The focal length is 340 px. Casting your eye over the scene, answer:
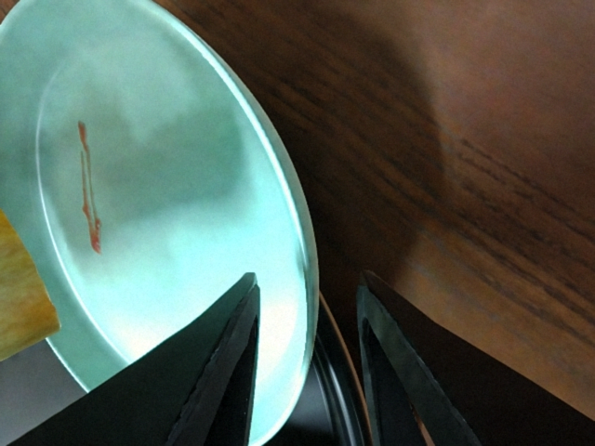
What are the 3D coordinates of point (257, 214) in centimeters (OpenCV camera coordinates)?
(-1.4, -0.3, 11.5)

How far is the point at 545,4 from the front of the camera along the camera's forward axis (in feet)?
0.341

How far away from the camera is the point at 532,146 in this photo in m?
0.109

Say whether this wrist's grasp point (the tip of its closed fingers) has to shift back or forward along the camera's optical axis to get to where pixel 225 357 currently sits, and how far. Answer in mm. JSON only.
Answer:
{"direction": "back", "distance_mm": 45}

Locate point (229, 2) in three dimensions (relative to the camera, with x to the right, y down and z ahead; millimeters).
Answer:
(-29, -95, 144)

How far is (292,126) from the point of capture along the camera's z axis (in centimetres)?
13.9

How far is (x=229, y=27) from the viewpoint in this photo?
0.477 feet

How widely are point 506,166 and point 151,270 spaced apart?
148mm

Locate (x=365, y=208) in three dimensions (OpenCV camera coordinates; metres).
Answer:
(0.027, -0.006, 0.132)

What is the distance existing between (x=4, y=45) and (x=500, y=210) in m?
0.194

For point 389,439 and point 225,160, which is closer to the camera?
point 389,439

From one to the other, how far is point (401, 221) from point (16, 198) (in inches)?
7.62

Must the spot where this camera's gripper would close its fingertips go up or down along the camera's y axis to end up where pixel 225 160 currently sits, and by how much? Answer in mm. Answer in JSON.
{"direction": "up", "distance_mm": 41}

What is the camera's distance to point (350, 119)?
0.130m

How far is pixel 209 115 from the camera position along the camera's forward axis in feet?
0.372

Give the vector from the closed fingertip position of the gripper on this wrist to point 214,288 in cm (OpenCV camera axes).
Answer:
(-3.7, 0.7, 3.6)

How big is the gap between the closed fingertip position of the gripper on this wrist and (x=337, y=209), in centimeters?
4.6

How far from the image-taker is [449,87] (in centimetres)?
11.6

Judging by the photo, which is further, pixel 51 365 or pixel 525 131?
pixel 51 365

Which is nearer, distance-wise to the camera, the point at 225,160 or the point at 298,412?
the point at 225,160

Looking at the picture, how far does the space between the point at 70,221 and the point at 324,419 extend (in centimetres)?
15.9

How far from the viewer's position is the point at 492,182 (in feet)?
0.376

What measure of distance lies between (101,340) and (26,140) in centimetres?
11.2

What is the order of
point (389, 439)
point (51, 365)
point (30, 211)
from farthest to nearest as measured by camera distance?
point (51, 365)
point (30, 211)
point (389, 439)

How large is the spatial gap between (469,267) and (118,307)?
0.547 ft

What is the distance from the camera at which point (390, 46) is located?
0.400 feet

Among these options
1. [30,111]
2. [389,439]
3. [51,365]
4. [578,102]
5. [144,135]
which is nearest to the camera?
[389,439]
